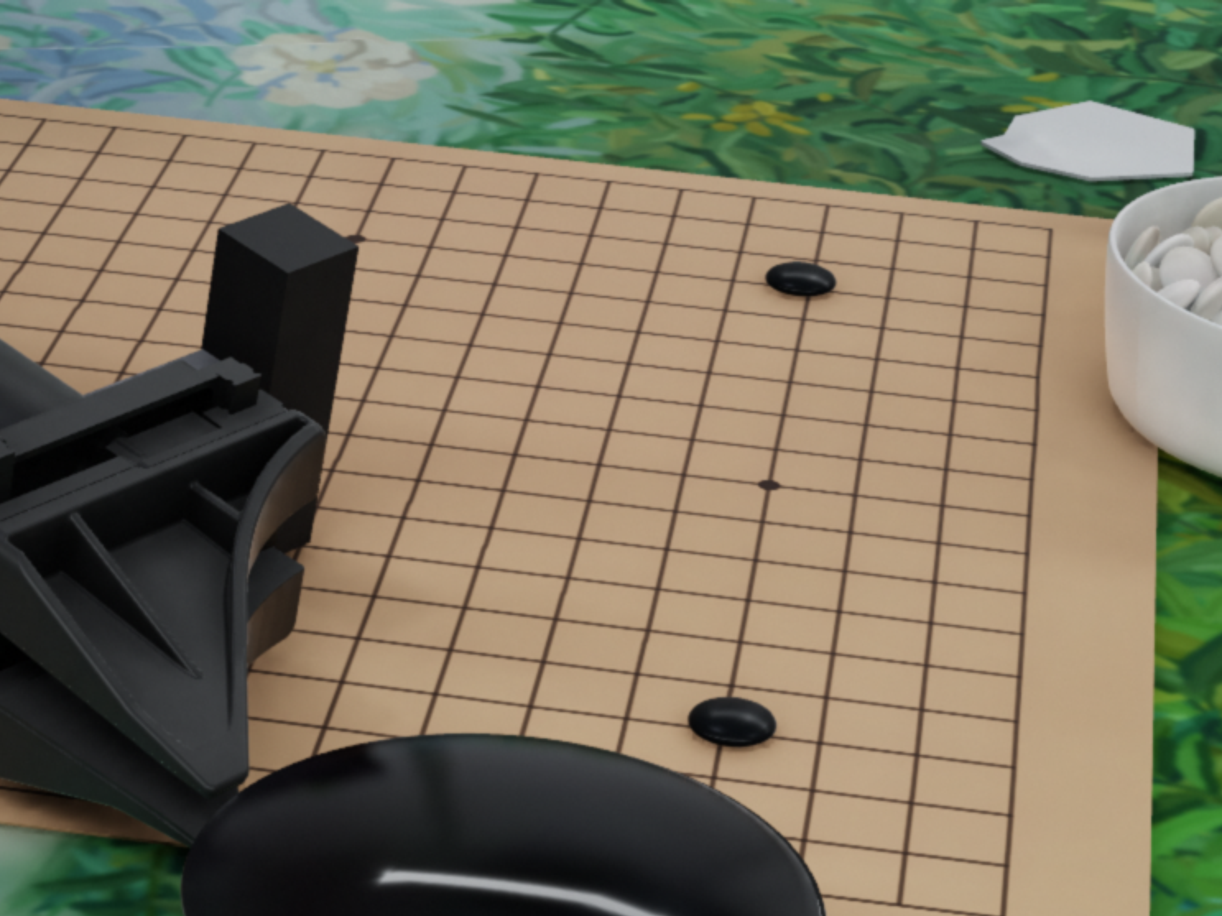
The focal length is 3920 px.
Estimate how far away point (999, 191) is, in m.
1.28
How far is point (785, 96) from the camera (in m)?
1.35
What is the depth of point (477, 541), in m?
1.04
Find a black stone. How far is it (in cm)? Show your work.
Position in the image: (708, 714)
Edges: (687, 721), (775, 721)
Span in the image = 775 - 687 = 88 px
Physical span ≈ 2.2 cm
Distance from the camera = focal length · physical span / span in the image = 3920 · 2.2 / 88 = 98.0 cm
